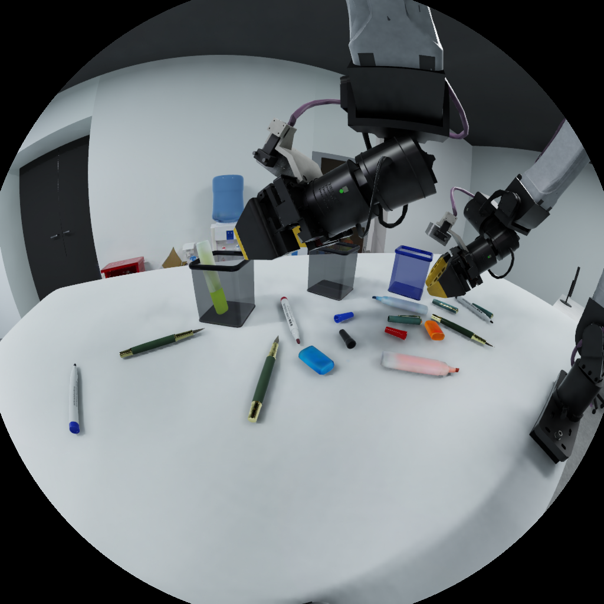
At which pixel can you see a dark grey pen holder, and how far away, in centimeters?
(335, 274), 40.6 centimeters

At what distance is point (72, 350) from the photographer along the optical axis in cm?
22.0

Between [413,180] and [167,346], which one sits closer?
[413,180]

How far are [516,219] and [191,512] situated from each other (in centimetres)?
51.0

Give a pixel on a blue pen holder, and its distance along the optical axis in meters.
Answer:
(411, 284), 0.440 meters

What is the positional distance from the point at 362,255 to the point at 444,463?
70.3cm

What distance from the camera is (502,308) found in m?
0.43

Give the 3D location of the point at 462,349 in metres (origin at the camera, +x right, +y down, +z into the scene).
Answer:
(0.260, 0.077, 0.287)

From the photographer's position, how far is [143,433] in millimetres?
149

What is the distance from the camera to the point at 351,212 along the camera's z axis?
16.8 centimetres

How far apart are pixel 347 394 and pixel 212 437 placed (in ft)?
0.47

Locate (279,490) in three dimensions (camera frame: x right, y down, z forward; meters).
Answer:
(-0.018, 0.145, 0.127)

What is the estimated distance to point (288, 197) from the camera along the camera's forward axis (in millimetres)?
160

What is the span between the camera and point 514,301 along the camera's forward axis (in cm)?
47.7

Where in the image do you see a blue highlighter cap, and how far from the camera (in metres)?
(314, 358), 0.254 metres

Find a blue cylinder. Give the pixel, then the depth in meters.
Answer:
(226, 201), 1.714 meters

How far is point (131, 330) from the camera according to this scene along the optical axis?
29.5 centimetres

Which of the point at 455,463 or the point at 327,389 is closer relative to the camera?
the point at 455,463

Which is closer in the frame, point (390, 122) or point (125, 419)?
point (390, 122)

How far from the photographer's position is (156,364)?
9.33 inches
